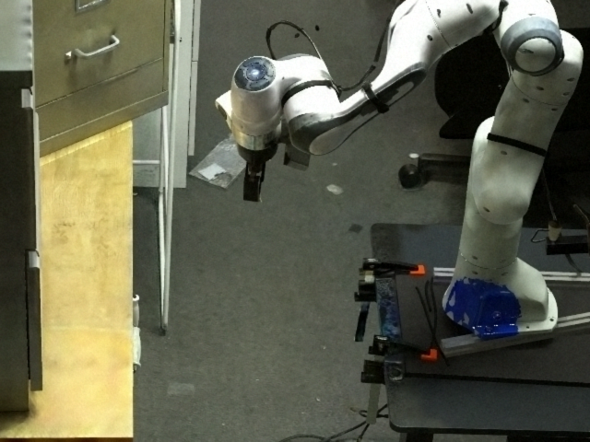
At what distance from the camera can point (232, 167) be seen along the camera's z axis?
16.459 ft

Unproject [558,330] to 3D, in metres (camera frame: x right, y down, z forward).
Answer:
(0.511, 0.212, 3.393)

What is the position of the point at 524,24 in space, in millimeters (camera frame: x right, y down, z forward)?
(381, -327, 2907)

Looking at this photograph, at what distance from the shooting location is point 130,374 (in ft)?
9.91

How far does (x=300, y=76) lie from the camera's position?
9.800 feet

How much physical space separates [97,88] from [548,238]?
1155mm

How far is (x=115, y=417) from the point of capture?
293.7cm

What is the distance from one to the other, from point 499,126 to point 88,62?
849 mm

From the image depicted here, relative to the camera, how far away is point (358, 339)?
3.63m

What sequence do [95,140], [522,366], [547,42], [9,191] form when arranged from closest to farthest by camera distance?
[9,191], [547,42], [522,366], [95,140]

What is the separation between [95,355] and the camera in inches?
120.13

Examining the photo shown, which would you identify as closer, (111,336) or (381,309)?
(111,336)

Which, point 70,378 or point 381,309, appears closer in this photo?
point 70,378

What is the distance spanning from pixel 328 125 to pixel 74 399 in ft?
2.08

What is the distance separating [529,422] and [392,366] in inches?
11.13

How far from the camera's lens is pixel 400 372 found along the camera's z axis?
3.30m

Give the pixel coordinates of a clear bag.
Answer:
(224, 169)

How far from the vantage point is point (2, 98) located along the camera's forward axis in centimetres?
253.8
